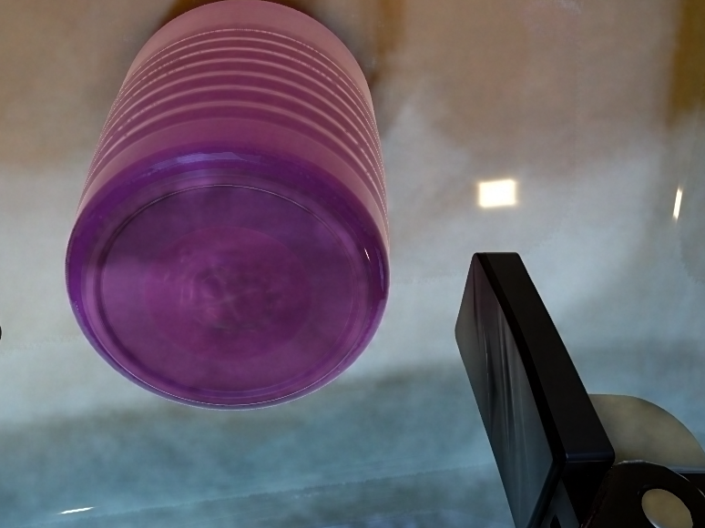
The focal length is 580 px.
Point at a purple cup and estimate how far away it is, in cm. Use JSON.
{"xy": [239, 180], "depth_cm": 9.0}
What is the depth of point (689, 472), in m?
0.069
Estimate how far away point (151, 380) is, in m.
0.108
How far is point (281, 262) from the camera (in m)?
0.099
